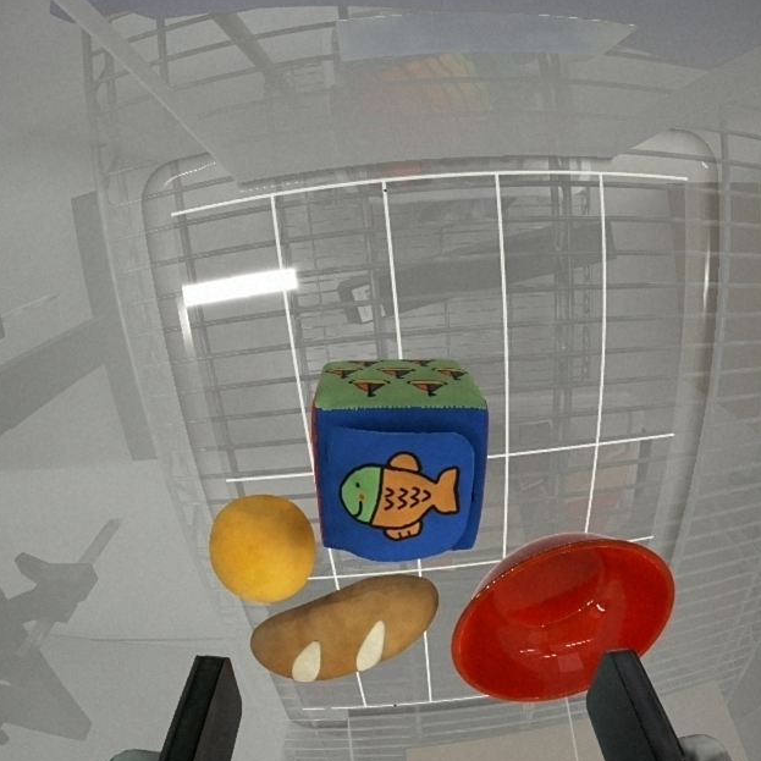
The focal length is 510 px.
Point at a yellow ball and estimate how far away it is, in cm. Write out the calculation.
Location: (280, 535)
Endpoints: (208, 548), (315, 548)
Size in the image = 315 - 208 = 107 px
Physical size ≈ 6.3 cm
Distance = focal length * physical size / size in the image = 510 * 6.3 / 107 = 30.0 cm
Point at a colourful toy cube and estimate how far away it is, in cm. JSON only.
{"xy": [422, 423], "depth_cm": 21.6}
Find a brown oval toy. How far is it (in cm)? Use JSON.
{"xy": [345, 635], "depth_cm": 30.8}
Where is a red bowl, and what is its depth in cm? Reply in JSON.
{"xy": [518, 628], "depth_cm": 36.8}
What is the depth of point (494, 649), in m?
0.355
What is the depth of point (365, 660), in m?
0.312
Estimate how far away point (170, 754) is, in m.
0.077
